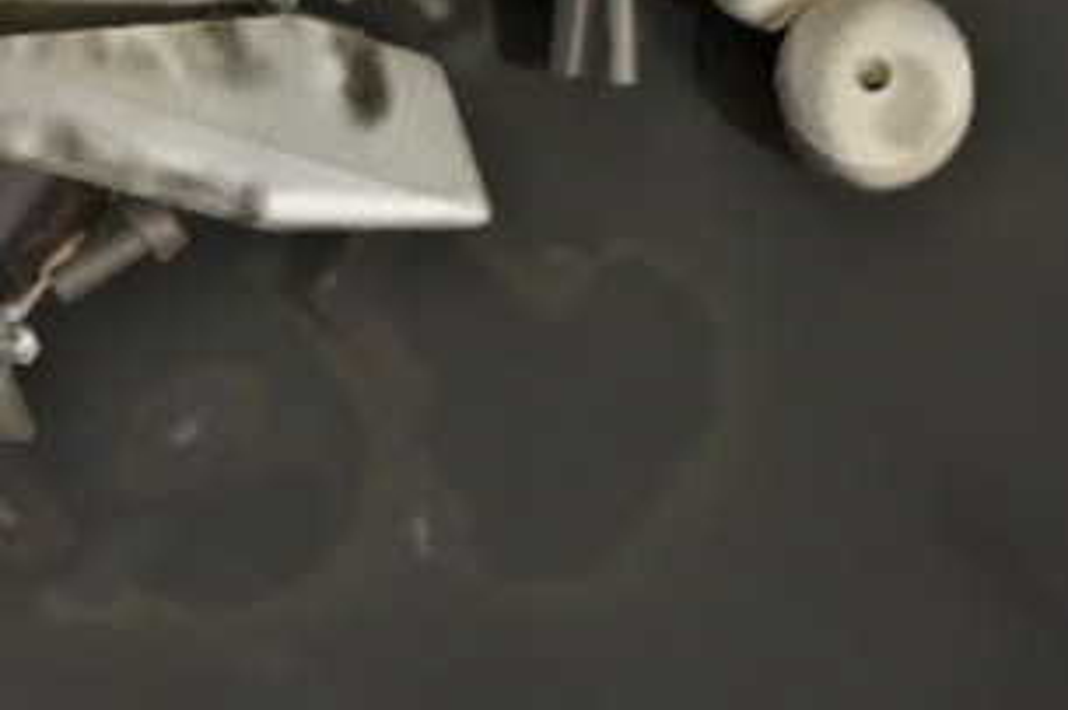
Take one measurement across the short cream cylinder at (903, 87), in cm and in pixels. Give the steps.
Physical span ≈ 1.7 cm
Edges: (777, 87), (972, 87)
Span in the image = 972 - 777 = 195 px
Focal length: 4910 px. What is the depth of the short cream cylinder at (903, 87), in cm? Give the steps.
Depth = focal length · physical span / span in the image = 4910 · 1.7 / 195 = 42.8 cm
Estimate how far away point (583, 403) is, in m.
0.44
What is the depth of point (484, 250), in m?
0.44
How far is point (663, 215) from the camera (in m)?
0.44
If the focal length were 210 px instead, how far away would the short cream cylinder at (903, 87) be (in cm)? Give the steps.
Depth = focal length · physical span / span in the image = 210 · 1.7 / 195 = 1.8 cm
